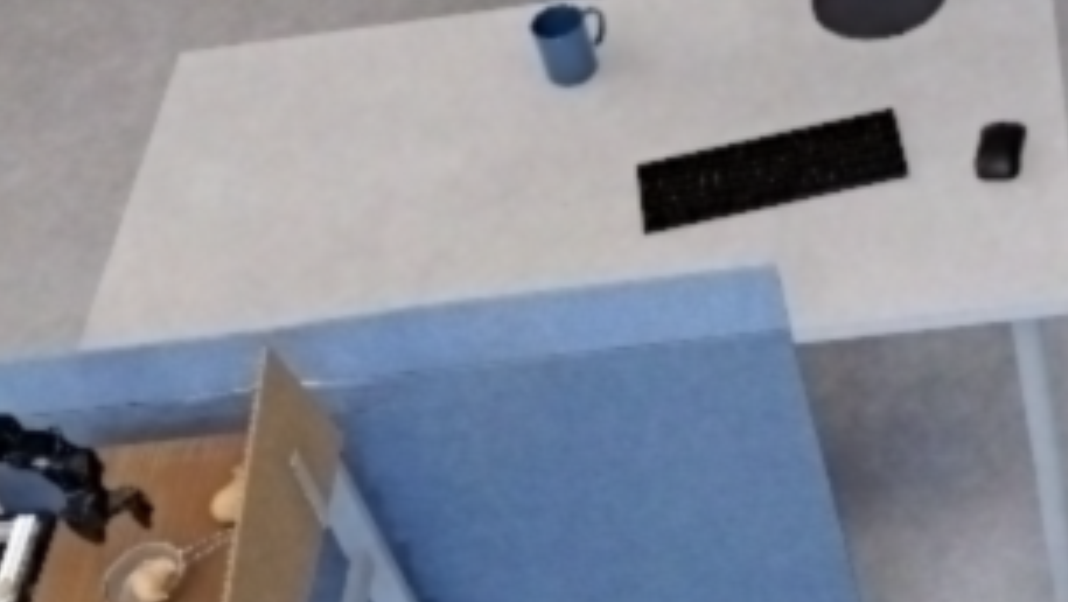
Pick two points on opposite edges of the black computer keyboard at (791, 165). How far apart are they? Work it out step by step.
Actual size: about 35.3 cm
Edge pixels: (641, 199), (899, 142)
Size in pixels = sqrt((899 - 641)^2 + (199 - 142)^2) = 264 px
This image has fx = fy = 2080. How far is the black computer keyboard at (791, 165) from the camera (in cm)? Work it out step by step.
Depth = focal length * actual size / size in pixels = 2080 * 35.3 / 264 = 278.1 cm
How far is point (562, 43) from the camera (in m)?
2.95
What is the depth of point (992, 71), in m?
2.87
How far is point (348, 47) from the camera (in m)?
3.18
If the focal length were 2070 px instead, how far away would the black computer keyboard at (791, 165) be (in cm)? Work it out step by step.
Depth = focal length * actual size / size in pixels = 2070 * 35.3 / 264 = 276.8 cm
